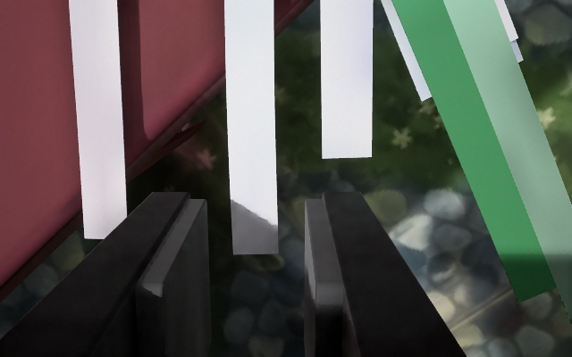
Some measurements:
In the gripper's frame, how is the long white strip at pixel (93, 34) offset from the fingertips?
Measured from the fingertips in the gripper's frame, the long white strip at pixel (93, 34) lies 2.8 centimetres left, 4.0 centimetres up and 0.7 centimetres forward.
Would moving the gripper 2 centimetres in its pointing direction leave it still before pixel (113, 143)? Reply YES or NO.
NO
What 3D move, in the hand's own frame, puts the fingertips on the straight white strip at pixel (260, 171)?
0.0 centimetres right, 1.6 centimetres up and 0.7 centimetres forward to reach the straight white strip at pixel (260, 171).
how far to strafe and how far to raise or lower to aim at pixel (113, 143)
Just 2.6 centimetres left and 2.1 centimetres up.
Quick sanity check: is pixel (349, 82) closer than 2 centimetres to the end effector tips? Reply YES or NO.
NO
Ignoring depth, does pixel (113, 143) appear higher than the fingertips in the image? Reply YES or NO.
YES.
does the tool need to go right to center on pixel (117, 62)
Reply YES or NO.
NO
